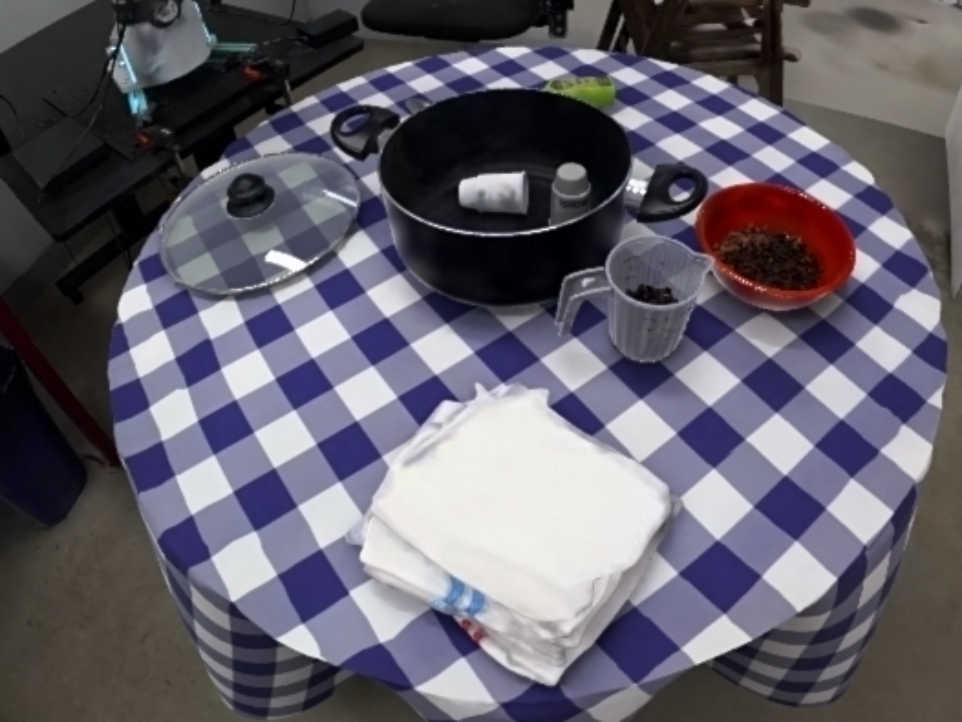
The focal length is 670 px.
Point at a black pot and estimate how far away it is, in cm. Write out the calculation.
Position in the image: (469, 251)
Edges: (387, 212), (702, 172)
Span in the image = sqrt((702 - 387)**2 + (212 - 172)**2) = 318 px
Physical span ~ 28.6 cm
Distance = focal length * physical span / span in the image = 670 * 28.6 / 318 = 60.3 cm
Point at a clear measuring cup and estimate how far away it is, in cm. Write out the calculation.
Position in the image: (661, 329)
Edges: (574, 273), (691, 313)
Span in the image = sqrt((691 - 574)**2 + (313 - 273)**2) = 124 px
Physical span ~ 10.2 cm
Distance = focal length * physical span / span in the image = 670 * 10.2 / 124 = 55.1 cm
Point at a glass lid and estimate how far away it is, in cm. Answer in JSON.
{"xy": [309, 207], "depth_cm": 71.3}
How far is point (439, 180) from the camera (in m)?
0.754
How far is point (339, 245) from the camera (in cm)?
70.5
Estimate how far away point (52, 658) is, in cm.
98.9
